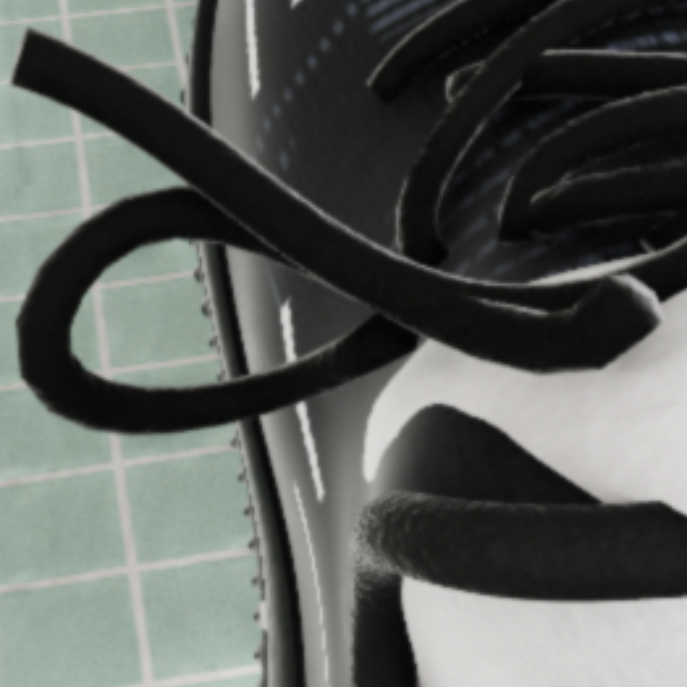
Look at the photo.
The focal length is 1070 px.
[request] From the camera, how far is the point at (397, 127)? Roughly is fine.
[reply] 12 cm
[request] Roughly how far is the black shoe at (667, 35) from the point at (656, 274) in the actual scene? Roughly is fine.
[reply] 5 cm
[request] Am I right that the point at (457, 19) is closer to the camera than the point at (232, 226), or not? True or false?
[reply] false
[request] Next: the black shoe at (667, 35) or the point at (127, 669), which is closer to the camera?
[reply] the black shoe at (667, 35)
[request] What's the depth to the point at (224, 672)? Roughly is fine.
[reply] 31 cm
